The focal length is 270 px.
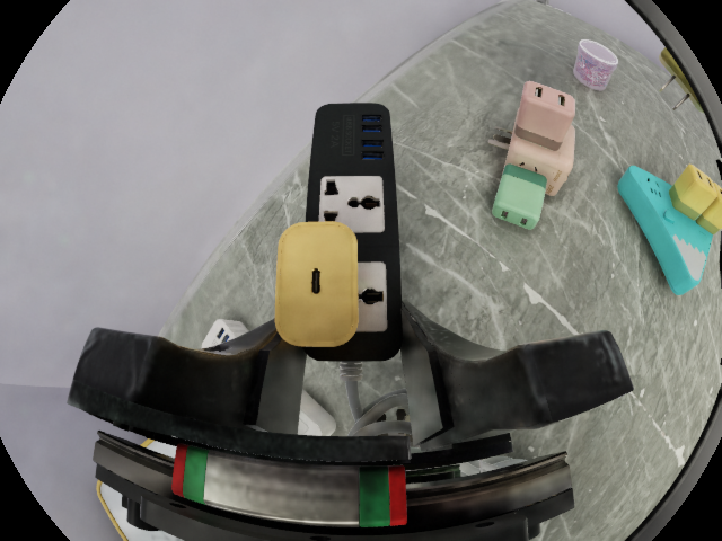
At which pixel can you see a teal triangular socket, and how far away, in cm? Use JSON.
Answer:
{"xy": [656, 201], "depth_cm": 14.4}

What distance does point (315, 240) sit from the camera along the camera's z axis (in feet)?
0.30

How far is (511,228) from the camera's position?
0.729 feet

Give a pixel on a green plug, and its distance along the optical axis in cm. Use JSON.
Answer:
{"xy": [513, 189], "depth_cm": 19.5}

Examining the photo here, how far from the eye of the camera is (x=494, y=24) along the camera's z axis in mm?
296

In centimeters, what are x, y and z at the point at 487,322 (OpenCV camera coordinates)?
(10.6, 4.4, 21.0)

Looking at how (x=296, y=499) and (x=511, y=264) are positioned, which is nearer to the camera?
(x=296, y=499)

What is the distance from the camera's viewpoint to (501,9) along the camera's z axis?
30.4 cm

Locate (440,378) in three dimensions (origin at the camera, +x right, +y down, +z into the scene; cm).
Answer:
(2.3, 3.1, 7.2)

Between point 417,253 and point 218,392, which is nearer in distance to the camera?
point 218,392

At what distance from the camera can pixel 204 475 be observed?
23mm

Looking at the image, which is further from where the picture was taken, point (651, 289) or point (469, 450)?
point (651, 289)

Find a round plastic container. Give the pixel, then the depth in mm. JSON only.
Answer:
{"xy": [590, 71], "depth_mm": 199}

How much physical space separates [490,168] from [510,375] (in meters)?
0.26

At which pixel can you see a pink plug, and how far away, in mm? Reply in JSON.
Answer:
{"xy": [546, 117], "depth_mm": 142}

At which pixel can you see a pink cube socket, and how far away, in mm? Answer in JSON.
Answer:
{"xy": [551, 162], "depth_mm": 173}

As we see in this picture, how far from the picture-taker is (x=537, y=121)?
15.0cm

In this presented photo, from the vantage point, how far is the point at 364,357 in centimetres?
12.4

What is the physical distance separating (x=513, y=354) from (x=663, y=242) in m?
0.28

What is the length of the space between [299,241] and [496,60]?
0.40 m

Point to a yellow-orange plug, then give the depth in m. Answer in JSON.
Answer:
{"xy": [305, 251], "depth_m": 0.091}

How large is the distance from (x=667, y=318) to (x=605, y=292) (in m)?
0.10

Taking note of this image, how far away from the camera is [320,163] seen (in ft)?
0.48
